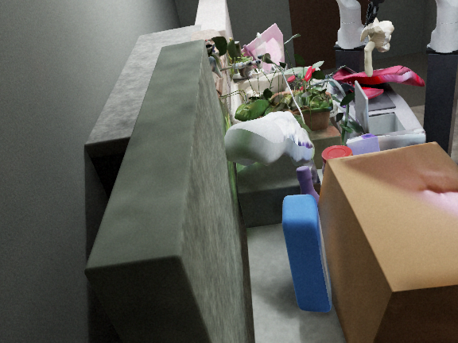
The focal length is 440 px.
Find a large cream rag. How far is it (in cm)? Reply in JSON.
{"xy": [383, 29], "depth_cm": 186.5}
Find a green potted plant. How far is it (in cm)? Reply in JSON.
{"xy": [314, 102], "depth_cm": 188.3}
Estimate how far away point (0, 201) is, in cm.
106.2
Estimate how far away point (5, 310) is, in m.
1.015
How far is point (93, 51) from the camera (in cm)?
185.2
